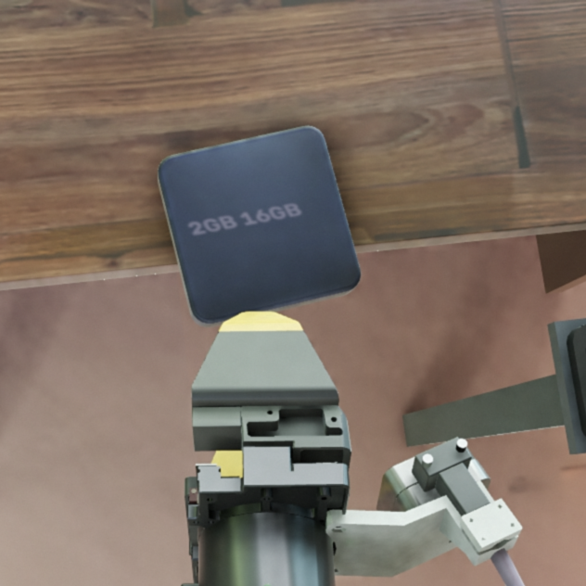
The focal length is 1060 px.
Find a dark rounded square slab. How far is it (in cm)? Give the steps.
Pixel: (259, 190)
Edges: (173, 246), (342, 204)
Apparent span = sqrt((342 - 173)**2 + (246 - 204)**2) = 174 px
Real span ~ 10.5 cm
Depth = focal length * real span / apparent span = 1060 * 10.5 / 174 = 64.0 cm
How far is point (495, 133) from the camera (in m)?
0.670
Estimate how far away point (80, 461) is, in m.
1.374
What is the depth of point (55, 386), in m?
1.388
